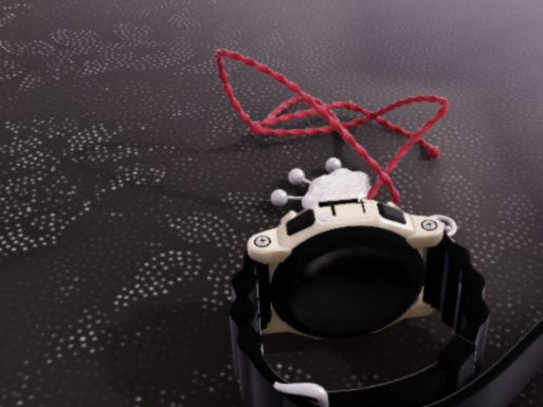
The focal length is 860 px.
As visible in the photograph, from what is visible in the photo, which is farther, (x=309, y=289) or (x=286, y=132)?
(x=286, y=132)

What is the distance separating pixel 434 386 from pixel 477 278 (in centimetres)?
3.2

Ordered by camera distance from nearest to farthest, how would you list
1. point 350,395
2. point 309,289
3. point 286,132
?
point 350,395
point 309,289
point 286,132

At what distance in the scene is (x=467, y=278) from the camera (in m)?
0.23

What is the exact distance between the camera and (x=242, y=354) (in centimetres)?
22.5

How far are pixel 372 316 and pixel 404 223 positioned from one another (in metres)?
0.03

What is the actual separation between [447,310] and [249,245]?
0.06m

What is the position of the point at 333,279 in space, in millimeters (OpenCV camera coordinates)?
(17, 21, 238)

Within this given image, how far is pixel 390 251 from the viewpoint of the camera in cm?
23.5

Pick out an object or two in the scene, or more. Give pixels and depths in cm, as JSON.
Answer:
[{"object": "red cord necklace", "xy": [351, 188], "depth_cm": 30.9}]

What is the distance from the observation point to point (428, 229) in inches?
9.35

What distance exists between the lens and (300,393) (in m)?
0.22

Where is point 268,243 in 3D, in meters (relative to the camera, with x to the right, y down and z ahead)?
(-0.001, 0.011, 0.236)

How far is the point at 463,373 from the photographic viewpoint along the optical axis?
0.22m

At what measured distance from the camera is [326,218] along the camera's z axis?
233mm

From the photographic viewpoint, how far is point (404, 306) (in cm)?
24.9

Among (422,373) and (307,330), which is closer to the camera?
(422,373)

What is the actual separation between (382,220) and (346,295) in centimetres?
2.5
